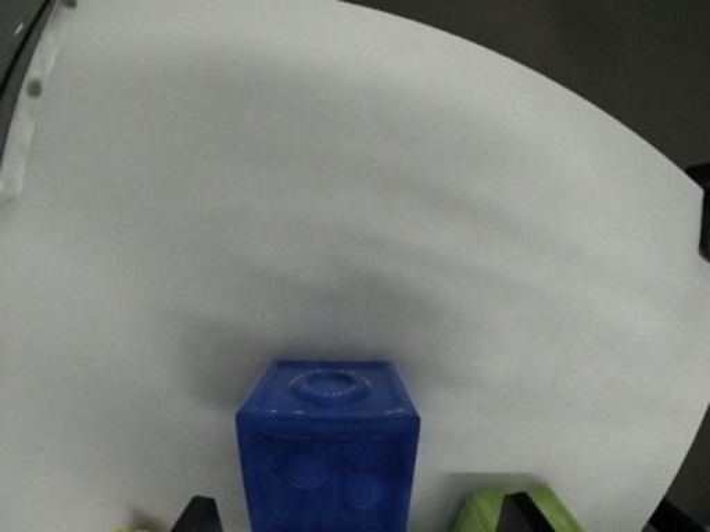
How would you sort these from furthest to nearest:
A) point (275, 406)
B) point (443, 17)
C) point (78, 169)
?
1. point (443, 17)
2. point (78, 169)
3. point (275, 406)

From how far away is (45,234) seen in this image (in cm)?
13.5

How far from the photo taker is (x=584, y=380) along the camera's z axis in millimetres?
148

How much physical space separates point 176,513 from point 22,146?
0.23 meters

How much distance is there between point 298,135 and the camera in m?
0.14

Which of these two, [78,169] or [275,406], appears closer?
[275,406]

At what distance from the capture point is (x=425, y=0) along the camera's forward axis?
0.86 meters

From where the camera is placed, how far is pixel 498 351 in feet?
0.47

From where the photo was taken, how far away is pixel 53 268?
13.6cm

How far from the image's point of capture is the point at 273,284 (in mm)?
140

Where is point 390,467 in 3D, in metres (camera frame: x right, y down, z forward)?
(0.011, 0.062, 0.093)

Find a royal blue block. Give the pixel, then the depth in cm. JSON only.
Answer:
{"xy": [301, 467], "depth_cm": 9.0}

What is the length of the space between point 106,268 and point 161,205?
4.4 centimetres

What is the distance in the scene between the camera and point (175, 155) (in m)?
0.14

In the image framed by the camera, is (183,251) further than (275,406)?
Yes

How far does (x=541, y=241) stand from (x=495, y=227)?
2.5cm

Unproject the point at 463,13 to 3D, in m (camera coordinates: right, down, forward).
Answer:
(0.349, -0.812, 0.862)
